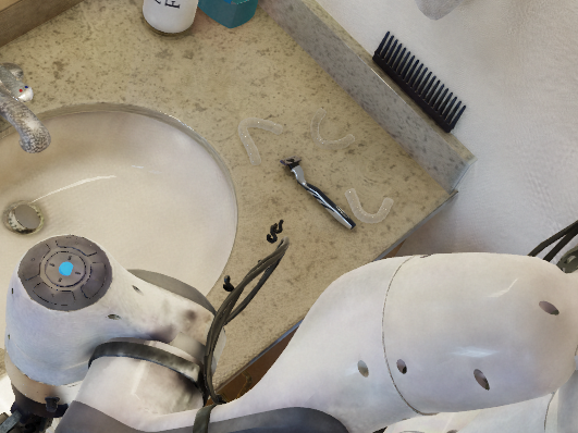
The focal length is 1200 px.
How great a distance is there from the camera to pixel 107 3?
5.726ft

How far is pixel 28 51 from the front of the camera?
167.2 cm

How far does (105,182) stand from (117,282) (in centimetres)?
84.0

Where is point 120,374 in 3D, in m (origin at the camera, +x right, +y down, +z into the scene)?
(-0.131, 0.123, 0.926)

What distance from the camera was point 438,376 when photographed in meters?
0.77

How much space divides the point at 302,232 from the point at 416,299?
85.4 centimetres

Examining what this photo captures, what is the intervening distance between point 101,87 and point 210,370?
2.673 ft

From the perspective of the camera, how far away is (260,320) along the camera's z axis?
1.55 metres

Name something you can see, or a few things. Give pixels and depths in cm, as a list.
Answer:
- black comb [405, 85]: 168.2 cm

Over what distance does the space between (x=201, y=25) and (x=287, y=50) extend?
0.423 ft

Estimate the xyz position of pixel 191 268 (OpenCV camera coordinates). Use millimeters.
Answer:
(-136, 72, 1673)

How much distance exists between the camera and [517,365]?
0.74 m

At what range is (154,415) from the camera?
2.950 feet

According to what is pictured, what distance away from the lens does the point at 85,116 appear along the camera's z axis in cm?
167.9

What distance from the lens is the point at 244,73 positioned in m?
1.74
